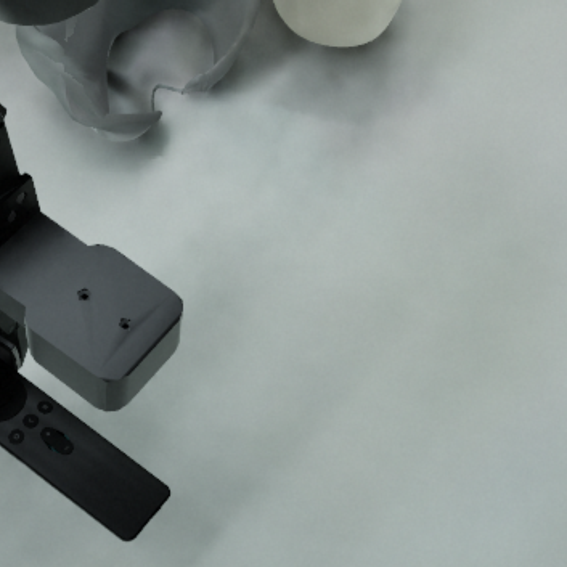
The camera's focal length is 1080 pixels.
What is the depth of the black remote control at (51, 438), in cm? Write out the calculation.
True size ≈ 3.6 cm
Opposite edges: (29, 468), (72, 413)
Apparent size = sqrt((72 - 29)^2 + (468 - 413)^2) = 70 px
Distance from the camera = focal length * true size / apparent size = 1080 * 3.6 / 70 = 55.5 cm
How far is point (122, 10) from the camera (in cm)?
77.1
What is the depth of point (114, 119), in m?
0.696
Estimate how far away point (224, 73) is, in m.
0.760
